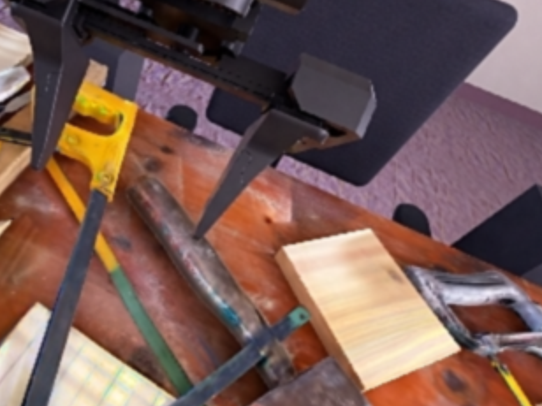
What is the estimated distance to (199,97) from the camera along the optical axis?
2.026 m

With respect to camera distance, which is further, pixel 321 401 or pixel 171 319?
pixel 171 319

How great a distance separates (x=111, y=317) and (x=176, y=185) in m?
0.168

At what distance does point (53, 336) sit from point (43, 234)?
111mm

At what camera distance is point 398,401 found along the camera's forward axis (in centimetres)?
39.9

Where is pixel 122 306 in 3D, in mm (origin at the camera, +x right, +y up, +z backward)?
(-126, -87, -327)

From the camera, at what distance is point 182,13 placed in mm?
178

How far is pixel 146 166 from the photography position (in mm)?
437

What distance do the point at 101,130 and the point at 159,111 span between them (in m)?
1.466

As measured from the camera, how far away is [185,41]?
0.612 ft

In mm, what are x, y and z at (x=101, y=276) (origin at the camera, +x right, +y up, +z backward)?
(-149, -65, -333)

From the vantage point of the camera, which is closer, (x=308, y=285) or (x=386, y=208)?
(x=308, y=285)

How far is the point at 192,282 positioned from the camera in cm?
34.5

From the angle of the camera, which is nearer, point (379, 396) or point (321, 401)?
point (321, 401)

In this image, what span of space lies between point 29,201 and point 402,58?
2.436 ft

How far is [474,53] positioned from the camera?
2.763 ft

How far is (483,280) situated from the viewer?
0.516 m
